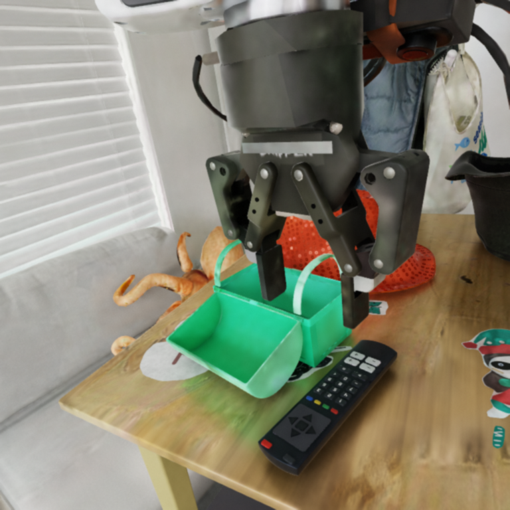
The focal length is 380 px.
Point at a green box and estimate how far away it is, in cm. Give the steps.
Location: (261, 345)
Opposite edges: (214, 276), (332, 351)
Apparent span = sqrt((332 - 214)^2 + (351 - 276)^2) = 140 px
Physical span: about 14.5 cm
Depth = focal length * physical span / apparent span = 380 * 14.5 / 140 = 39.4 cm
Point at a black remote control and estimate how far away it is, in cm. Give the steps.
Location: (346, 393)
Opposite edges: (313, 386), (345, 419)
Apparent span = sqrt((345 - 313)^2 + (419 - 386)^2) = 46 px
Physical span: about 3.8 cm
Depth = focal length * physical span / apparent span = 380 * 3.8 / 46 = 31.4 cm
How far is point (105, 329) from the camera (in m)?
1.304
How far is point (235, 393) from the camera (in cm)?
35.5
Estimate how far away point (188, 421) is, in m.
0.332
